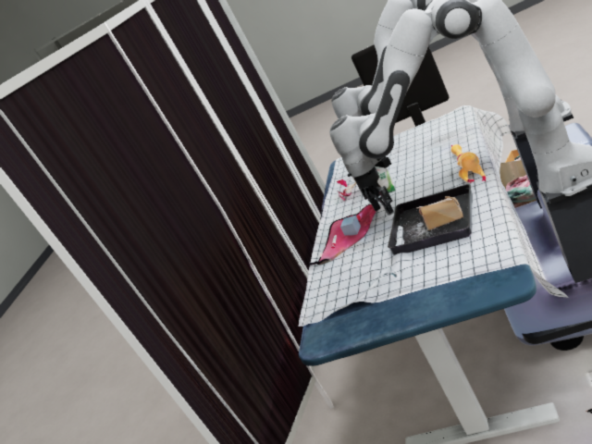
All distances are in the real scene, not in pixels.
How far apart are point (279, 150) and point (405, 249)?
1286mm

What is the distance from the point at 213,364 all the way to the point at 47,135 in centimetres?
90.1

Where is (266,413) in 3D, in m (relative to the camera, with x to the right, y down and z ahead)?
(-0.106, 0.697, 2.238)

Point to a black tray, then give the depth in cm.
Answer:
(409, 221), 218.7 cm

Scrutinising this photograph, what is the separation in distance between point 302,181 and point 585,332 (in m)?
1.581

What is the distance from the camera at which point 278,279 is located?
259.4 cm

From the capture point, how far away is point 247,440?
2.000 meters

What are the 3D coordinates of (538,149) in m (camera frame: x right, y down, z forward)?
(0.730, -0.218, 1.852)

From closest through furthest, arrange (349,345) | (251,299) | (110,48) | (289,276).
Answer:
(349,345), (110,48), (251,299), (289,276)

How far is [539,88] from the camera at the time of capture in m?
1.686

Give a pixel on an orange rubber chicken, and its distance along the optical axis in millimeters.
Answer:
(466, 160), 2235 millimeters

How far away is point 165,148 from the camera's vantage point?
2.035 m

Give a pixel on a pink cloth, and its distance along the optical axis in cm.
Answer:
(339, 245), 226.6 cm

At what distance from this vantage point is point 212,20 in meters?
2.854

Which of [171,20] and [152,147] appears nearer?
[152,147]

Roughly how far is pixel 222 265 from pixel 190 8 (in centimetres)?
123.4

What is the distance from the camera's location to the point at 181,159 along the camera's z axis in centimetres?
208.8

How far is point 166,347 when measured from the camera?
1.702 metres

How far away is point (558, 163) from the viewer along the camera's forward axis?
1.848 metres

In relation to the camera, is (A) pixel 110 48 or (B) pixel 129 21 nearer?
(A) pixel 110 48

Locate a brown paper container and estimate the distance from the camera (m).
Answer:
(433, 215), 2.050 m
